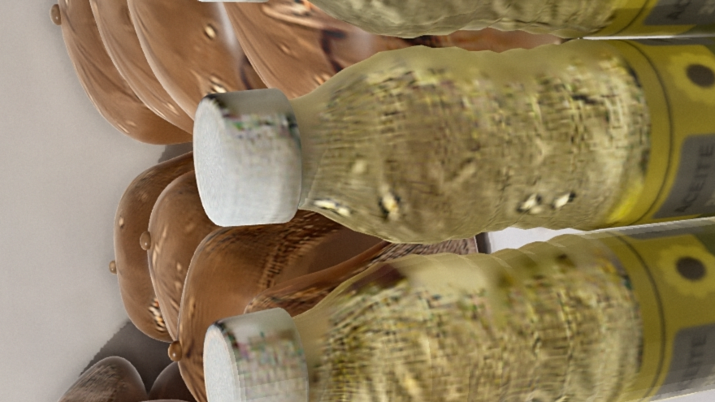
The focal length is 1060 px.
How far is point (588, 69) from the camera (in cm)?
25.1
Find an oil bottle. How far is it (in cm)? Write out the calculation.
Position in the image: (590, 120)
Endpoints: (532, 48), (539, 227)
Span in pixels = √((539 - 532)² + (227 - 48)²) = 179 px
Physical span ≈ 4.3 cm
Depth = focal length · physical span / span in pixels = 1060 · 4.3 / 179 = 25.5 cm
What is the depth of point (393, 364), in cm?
24.0
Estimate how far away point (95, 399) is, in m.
0.689
